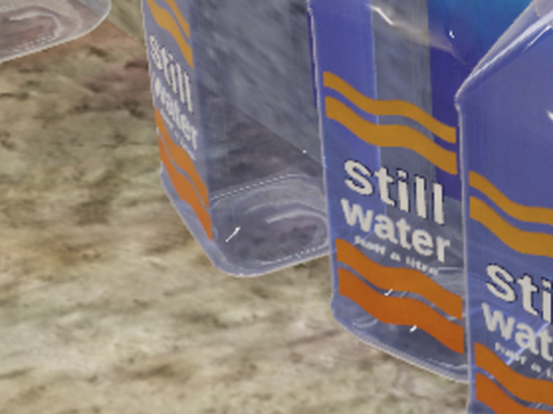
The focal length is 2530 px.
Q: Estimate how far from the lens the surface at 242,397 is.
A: 29.8 in
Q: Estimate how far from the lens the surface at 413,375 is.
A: 29.9 in
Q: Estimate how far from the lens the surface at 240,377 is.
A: 30.1 in
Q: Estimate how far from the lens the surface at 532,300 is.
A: 26.6 in
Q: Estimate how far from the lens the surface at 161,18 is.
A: 30.1 in
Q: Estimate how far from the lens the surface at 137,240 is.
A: 32.4 in
